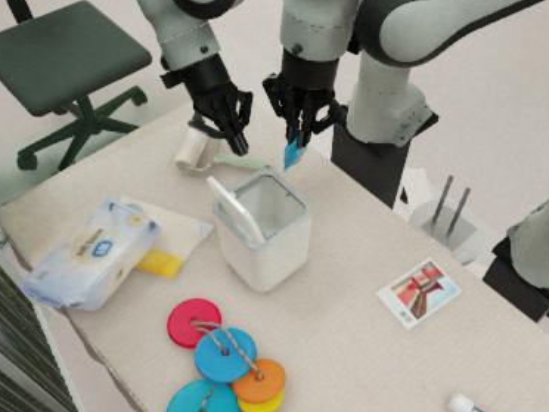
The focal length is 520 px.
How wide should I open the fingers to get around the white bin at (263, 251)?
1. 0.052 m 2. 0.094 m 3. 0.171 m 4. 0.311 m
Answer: 3. 0.171 m
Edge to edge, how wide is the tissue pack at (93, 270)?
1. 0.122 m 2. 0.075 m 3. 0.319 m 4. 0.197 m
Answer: 1. 0.122 m
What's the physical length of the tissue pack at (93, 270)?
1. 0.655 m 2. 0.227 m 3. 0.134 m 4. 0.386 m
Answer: 2. 0.227 m
